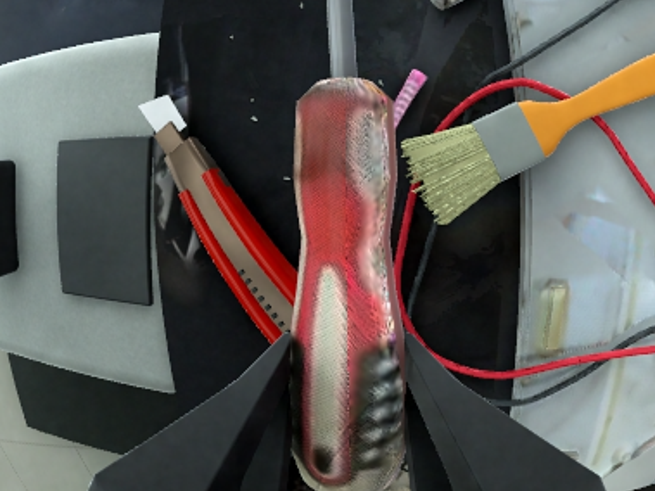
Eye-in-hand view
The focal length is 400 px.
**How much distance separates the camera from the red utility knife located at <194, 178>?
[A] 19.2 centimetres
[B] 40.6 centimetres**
A

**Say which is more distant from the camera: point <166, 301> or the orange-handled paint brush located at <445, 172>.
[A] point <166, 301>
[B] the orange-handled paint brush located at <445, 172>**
A

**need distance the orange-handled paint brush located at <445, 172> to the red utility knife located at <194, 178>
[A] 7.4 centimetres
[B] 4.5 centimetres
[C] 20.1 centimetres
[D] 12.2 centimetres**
D

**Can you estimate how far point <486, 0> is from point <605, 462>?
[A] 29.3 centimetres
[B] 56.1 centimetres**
A

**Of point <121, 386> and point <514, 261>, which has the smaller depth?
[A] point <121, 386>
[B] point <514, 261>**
B

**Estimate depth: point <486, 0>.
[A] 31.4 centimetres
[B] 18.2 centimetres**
B

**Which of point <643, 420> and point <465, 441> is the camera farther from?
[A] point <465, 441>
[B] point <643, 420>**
B

